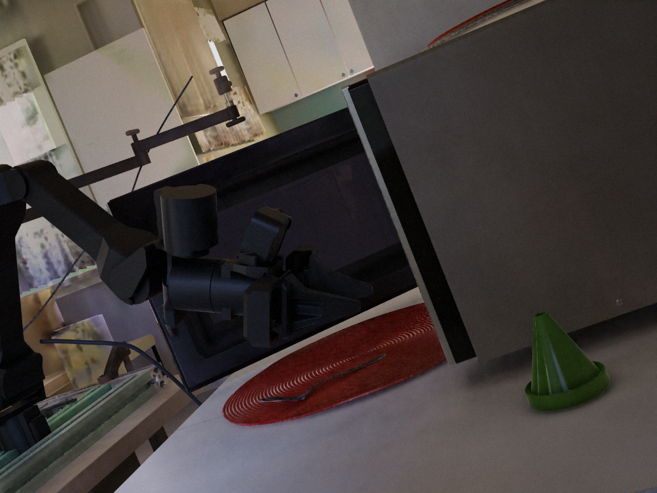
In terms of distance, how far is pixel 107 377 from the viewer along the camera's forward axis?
140.2cm

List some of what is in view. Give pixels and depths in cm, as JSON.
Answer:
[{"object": "utensil", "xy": [301, 397], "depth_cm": 101.9}, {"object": "green funnel", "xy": [563, 374], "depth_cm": 70.3}]

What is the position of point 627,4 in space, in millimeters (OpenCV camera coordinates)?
(251, -203, 750)

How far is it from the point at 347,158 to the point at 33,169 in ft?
1.52

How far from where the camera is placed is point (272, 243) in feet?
2.91

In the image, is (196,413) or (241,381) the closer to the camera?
(196,413)

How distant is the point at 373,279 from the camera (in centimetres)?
129.0

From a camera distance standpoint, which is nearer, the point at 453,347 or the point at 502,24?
the point at 502,24

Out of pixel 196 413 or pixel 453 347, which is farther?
pixel 196 413

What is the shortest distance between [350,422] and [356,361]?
0.22m

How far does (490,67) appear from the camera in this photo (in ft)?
2.54

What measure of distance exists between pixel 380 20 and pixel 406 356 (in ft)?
2.00

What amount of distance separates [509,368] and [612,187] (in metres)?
0.20

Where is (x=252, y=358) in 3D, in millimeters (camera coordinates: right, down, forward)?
(-105, 155, 1232)

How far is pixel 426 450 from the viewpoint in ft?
2.38

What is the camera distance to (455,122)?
0.79m

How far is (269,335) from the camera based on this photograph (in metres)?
0.83

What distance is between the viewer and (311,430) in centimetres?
89.7
